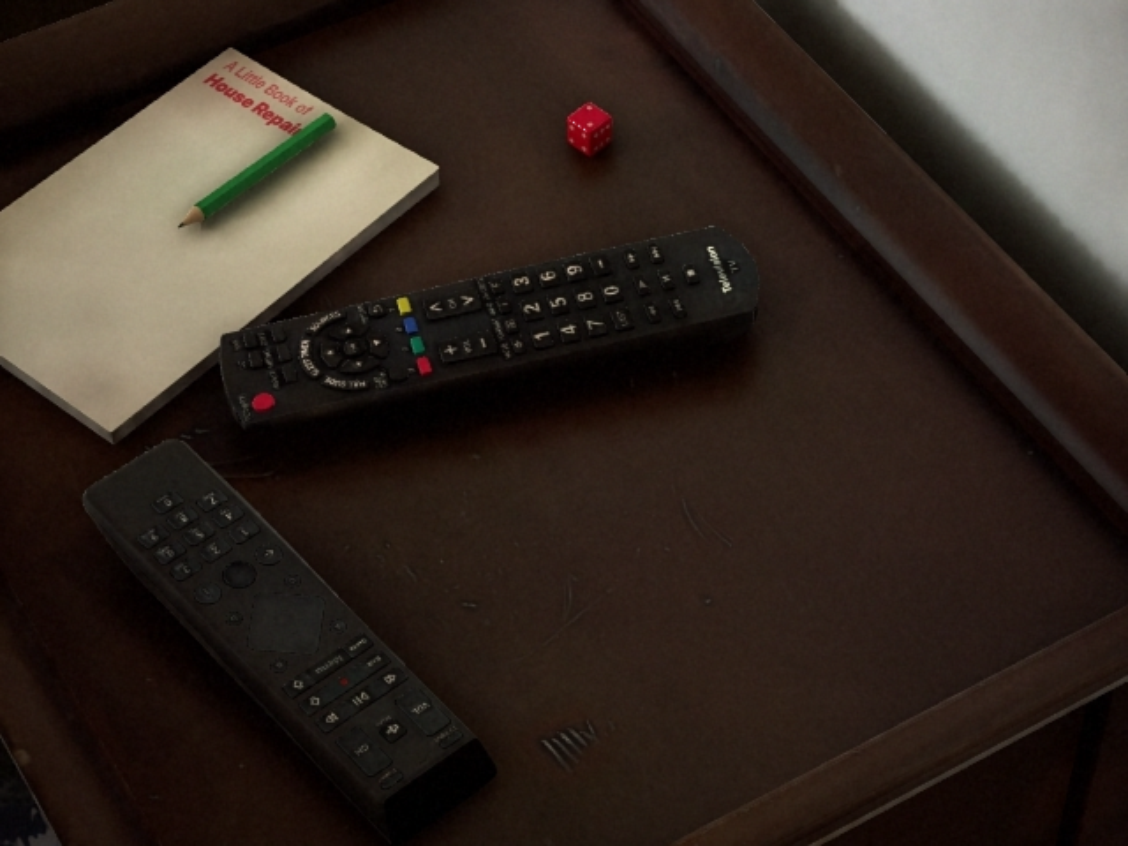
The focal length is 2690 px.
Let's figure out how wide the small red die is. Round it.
The small red die: about 2cm.
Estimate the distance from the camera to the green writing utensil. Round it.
Maybe 112cm.
